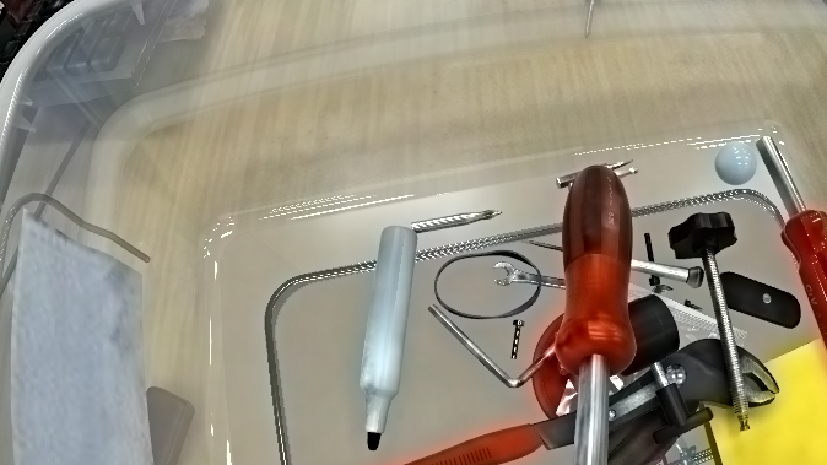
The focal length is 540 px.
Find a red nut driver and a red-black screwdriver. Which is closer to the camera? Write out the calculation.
Red nut driver: pixel (806, 225), depth ≈ 24.1 cm
Red-black screwdriver: pixel (598, 248), depth ≈ 20.7 cm
Compare the depths: 20.7 < 24.1
Closer to the camera: red-black screwdriver
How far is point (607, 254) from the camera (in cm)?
20.5
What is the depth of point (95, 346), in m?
0.145
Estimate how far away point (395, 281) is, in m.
0.231
